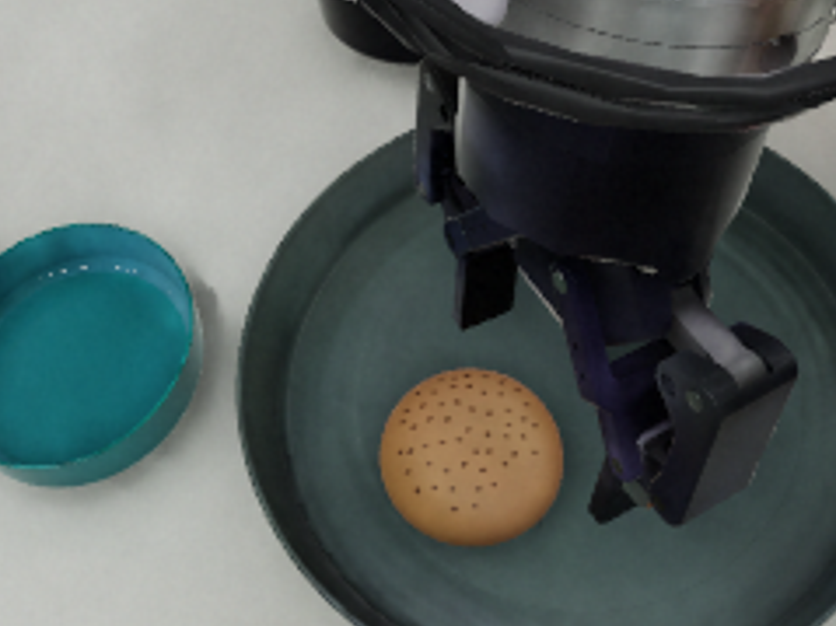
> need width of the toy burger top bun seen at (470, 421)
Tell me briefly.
6.4 centimetres wide.
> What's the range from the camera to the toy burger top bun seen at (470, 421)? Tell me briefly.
Estimated at 36.3 centimetres.
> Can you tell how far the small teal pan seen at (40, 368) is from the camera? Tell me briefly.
Depth: 41.0 centimetres.
